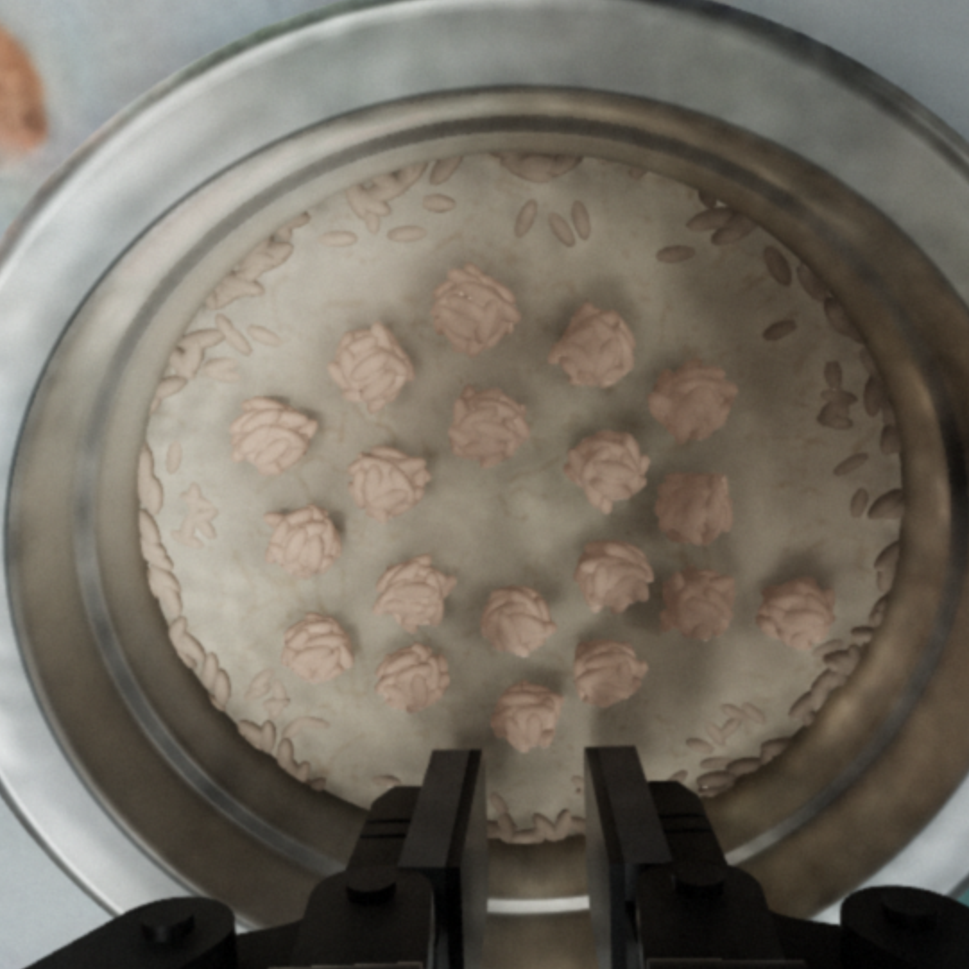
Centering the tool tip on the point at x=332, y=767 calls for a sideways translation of 3 centimetres left.
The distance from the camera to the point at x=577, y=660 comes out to 15 centimetres.
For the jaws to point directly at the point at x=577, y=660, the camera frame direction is up.
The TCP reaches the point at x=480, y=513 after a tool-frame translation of 1 centimetre left, 4 centimetres up and 1 centimetre forward.
